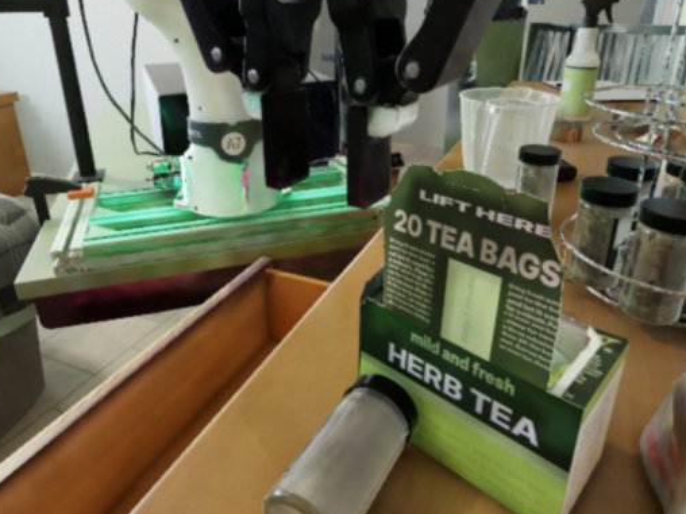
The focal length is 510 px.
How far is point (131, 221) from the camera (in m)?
0.778
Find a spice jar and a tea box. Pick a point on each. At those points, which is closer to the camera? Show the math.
Spice jar: at (332, 494), depth ~ 23.2 cm
Tea box: at (453, 275), depth ~ 25.5 cm
Compare the depths: 23.2 < 25.5
Closer: spice jar
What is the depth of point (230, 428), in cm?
31.8
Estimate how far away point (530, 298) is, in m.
0.229
